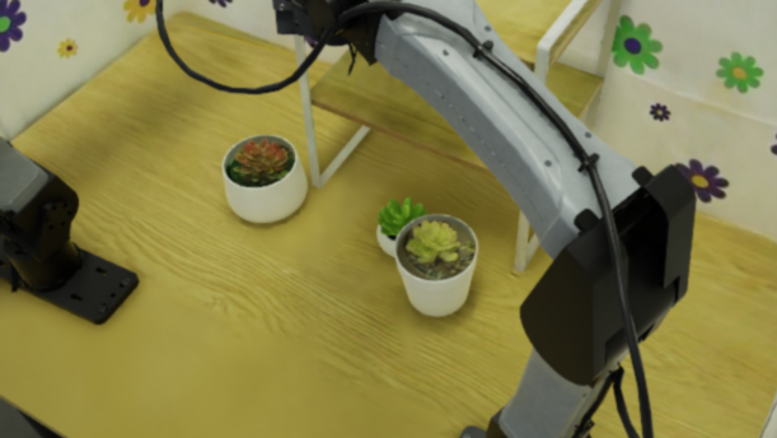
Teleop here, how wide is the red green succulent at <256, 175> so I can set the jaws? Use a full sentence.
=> The estimated width of the red green succulent at <256, 175> is 0.094 m.
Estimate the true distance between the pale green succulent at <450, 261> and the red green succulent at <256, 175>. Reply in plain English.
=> Straight-line distance, the pale green succulent at <450, 261> to the red green succulent at <256, 175>: 0.282 m.
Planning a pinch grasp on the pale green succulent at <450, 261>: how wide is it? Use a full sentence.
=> The pale green succulent at <450, 261> is roughly 0.084 m across.
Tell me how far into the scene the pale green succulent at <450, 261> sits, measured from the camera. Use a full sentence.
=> The distance between the lens and the pale green succulent at <450, 261> is 0.898 m.
